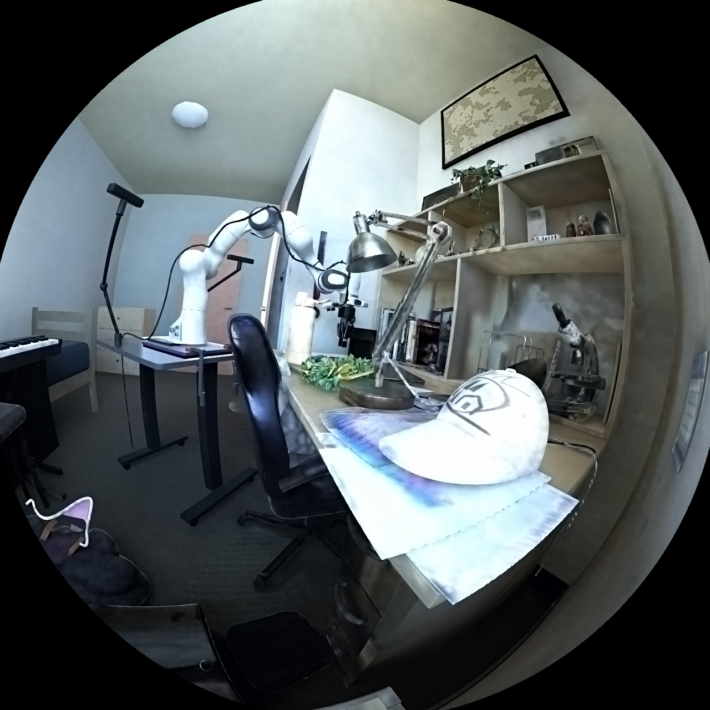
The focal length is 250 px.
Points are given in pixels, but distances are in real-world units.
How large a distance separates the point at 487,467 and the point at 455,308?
730 mm

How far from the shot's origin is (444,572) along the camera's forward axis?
0.118m

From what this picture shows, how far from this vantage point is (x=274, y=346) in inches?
100.52

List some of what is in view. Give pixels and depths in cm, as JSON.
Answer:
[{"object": "white baseball cap", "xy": [454, 448], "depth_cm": 23.5}, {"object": "cream water bottle", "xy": [305, 325], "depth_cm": 85.3}, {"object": "black office chair", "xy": [310, 491], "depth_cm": 54.8}, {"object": "silver desk lamp", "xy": [359, 252], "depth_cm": 60.3}, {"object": "black rounded square", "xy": [302, 636], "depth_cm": 37.5}]

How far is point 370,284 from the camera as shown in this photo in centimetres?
147.9

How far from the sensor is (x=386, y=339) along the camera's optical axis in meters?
0.542

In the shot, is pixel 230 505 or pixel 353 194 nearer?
pixel 230 505

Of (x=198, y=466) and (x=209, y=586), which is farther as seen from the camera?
(x=198, y=466)

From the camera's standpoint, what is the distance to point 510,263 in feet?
2.456

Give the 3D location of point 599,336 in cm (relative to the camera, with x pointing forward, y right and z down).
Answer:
(53.2, 77.8, -5.9)

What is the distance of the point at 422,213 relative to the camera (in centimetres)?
103.4

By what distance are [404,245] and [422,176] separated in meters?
0.639

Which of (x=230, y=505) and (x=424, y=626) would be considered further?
(x=230, y=505)

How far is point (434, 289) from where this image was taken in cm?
131.2

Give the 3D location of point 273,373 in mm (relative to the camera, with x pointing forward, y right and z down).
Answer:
(460, -154, 35)

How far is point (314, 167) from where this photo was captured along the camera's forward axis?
1209mm

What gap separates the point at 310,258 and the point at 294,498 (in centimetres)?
94.3

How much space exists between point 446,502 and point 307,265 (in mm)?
1071
